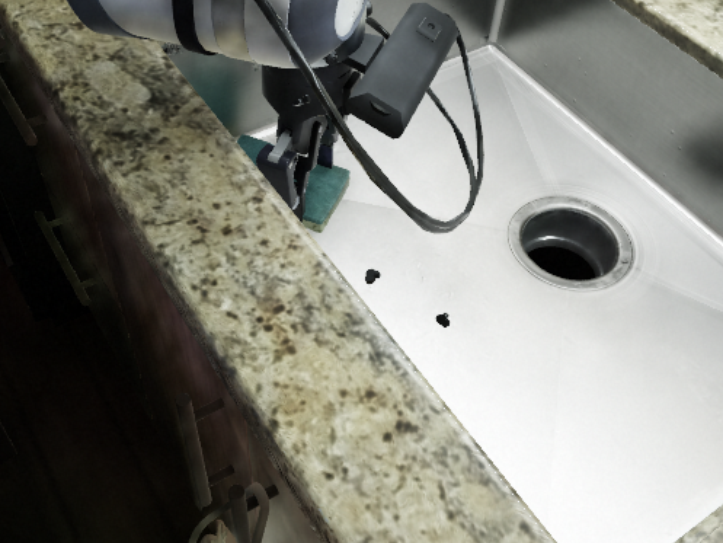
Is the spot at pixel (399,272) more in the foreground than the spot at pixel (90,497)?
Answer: Yep.
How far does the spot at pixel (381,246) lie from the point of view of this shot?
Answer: About 0.743 m.
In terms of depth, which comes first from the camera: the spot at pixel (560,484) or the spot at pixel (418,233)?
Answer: The spot at pixel (560,484).
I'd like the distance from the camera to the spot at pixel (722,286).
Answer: About 0.732 m.
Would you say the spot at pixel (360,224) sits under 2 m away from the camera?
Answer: Yep.
